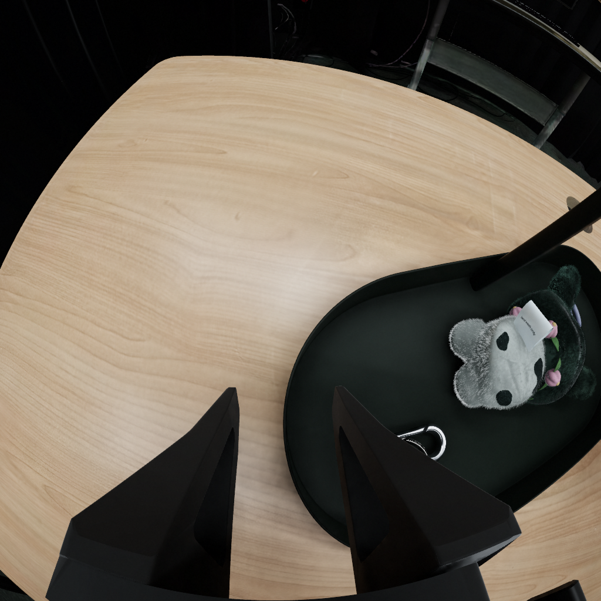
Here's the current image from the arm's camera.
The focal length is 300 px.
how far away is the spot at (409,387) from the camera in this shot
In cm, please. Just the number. 15.6
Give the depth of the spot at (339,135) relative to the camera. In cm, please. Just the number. 22.1
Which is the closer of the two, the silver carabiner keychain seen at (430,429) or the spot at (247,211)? silver carabiner keychain seen at (430,429)
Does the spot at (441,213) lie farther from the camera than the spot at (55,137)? No.
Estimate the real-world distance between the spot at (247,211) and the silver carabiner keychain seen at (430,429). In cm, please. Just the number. 17.6
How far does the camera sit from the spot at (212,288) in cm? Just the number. 17.2
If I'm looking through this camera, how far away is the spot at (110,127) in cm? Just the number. 22.2
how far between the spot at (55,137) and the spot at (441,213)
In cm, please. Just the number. 130.4
